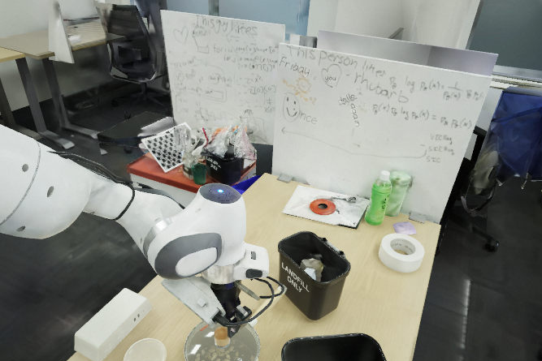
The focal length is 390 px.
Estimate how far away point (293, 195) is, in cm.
153.0
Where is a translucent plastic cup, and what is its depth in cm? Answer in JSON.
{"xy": [151, 360], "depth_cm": 91.4}
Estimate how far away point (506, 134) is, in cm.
186.4
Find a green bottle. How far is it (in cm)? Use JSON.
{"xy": [378, 188], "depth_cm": 131.3}
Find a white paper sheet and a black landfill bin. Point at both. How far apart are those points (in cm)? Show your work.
White paper sheet: at (349, 212), depth: about 145.2 cm
Black landfill bin: at (333, 261), depth: about 104.6 cm
Offset in the image plane: about 16.8 cm
Depth offset = 145.2 - 104.6 = 40.6 cm
Straight-line distance = sqrt(offset in the image plane^2 + depth offset^2) = sqrt(16.8^2 + 40.6^2) = 43.9 cm
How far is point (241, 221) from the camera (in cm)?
64.6
